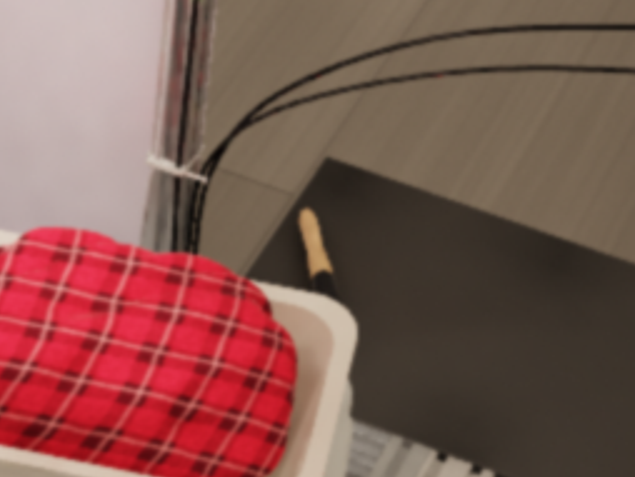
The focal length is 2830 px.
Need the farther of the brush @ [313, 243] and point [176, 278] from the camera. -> brush @ [313, 243]
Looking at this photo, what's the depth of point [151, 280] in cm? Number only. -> 205
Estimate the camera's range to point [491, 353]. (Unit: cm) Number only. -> 239
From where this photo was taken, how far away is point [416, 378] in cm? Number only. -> 236
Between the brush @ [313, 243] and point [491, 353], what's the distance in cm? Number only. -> 19
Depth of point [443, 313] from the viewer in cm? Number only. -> 242
